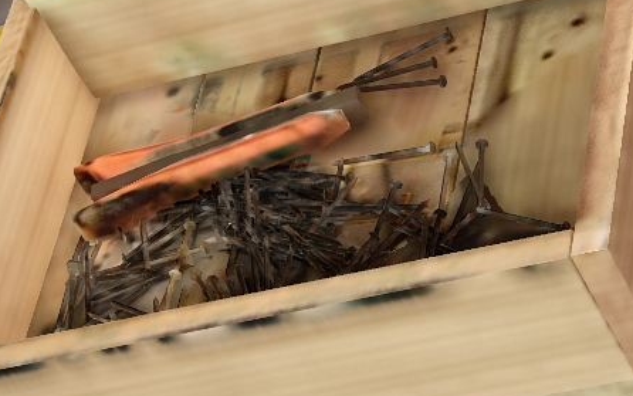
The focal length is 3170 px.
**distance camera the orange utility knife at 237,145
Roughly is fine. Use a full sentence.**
The distance from the camera to the orange utility knife at 237,145 is 1.4 meters.

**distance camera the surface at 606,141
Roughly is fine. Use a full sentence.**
The distance from the camera to the surface at 606,141 is 1.2 meters.

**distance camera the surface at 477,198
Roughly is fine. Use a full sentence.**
The distance from the camera to the surface at 477,198 is 1.3 meters.

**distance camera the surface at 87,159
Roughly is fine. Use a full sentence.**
The distance from the camera to the surface at 87,159 is 1.4 meters.

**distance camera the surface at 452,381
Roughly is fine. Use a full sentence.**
The distance from the camera to the surface at 452,381 is 1.2 meters.

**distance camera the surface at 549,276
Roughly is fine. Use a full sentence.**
The distance from the camera to the surface at 549,276 is 1.2 meters.

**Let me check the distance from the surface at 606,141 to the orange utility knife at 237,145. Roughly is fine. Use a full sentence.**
The distance separating the surface at 606,141 and the orange utility knife at 237,145 is roughly 0.2 meters.

